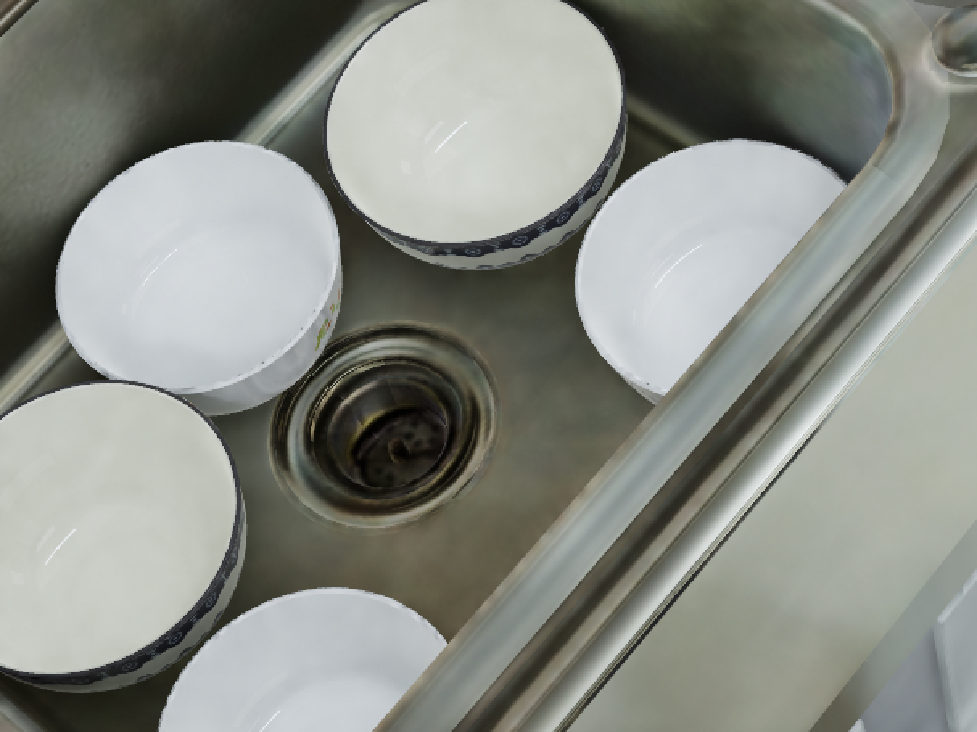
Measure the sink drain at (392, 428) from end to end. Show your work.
Actual size ≈ 7.6 cm
Endpoints: (318, 466), (456, 397)
Apparent size = √((456 − 318)² + (466 − 397)²) = 154 px
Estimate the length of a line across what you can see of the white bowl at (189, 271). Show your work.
Actual size ≈ 14.5 cm
Endpoints: (75, 221), (336, 318)
Apparent size = √((336 − 75)² + (318 − 221)²) = 278 px
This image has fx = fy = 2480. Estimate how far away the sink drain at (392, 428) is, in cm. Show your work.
Depth = focal length × actual size / apparent size = 2480 × 7.6 / 154 = 122.4 cm
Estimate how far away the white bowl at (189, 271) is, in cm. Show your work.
Depth = focal length × actual size / apparent size = 2480 × 14.5 / 278 = 129.4 cm
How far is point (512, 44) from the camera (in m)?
1.278
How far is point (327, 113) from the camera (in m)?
1.233
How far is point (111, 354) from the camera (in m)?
1.248
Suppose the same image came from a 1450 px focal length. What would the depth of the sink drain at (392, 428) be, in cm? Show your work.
Depth = focal length × actual size / apparent size = 1450 × 7.6 / 154 = 71.6 cm
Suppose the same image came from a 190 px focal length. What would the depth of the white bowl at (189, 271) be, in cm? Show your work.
Depth = focal length × actual size / apparent size = 190 × 14.5 / 278 = 9.9 cm
